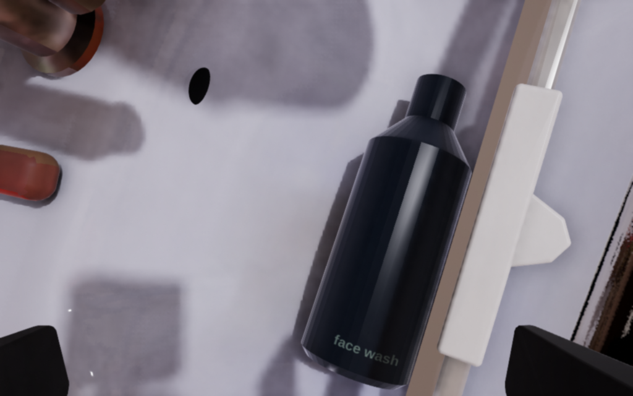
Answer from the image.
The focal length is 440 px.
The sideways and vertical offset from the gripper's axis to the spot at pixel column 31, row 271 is 12.6 centimeters to the left and 4.9 centimeters down.
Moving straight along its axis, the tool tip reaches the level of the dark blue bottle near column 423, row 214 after 13.6 centimeters.
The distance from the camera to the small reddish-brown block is 18.8 centimeters.
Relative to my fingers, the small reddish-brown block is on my left.
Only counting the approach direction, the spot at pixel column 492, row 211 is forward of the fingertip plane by 13.6 centimeters.
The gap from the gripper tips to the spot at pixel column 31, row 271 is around 17.8 centimeters.
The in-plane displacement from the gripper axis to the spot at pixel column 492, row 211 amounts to 9.1 centimeters to the right and 2.8 centimeters down.
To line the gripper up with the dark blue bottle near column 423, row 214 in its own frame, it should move 5.7 centimeters to the right and 2.9 centimeters down.
